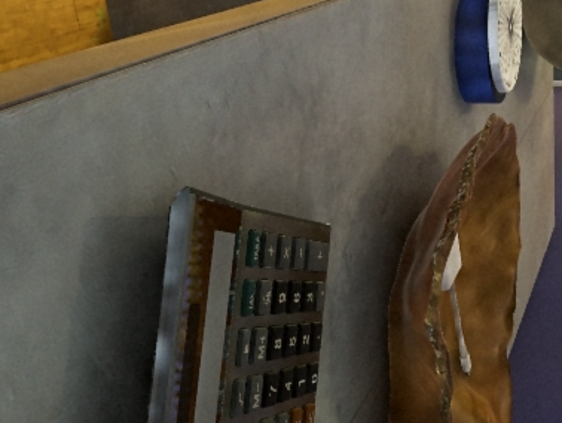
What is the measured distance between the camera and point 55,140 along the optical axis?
0.589 ft

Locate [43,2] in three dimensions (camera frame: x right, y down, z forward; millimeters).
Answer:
(-409, -361, 1128)

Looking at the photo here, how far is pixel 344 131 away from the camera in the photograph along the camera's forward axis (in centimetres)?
35.4

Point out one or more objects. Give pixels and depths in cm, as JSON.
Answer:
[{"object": "silver bowl", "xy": [558, 35], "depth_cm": 73.6}, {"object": "white slotted disc", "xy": [509, 43], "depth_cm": 55.2}, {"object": "white adapter", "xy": [449, 279], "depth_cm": 46.7}, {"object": "blue tape roll", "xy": [467, 17], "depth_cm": 52.8}]

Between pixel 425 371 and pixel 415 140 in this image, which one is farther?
pixel 415 140

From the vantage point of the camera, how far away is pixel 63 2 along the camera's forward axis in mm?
1168

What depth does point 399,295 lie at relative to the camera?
0.416 meters

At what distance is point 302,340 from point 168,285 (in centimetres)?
11.4

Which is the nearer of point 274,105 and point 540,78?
point 274,105

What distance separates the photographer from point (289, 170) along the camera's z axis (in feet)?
0.990

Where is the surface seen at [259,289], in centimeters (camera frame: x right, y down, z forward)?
(-0.8, 2.9, 25.3)

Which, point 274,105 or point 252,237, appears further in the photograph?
point 274,105

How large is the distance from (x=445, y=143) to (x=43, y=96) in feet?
1.294

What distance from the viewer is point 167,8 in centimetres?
120.7

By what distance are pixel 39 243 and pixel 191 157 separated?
0.072 m

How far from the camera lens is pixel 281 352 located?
0.277 meters

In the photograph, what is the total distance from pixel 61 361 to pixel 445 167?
396 millimetres

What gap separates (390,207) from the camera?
42.3 centimetres
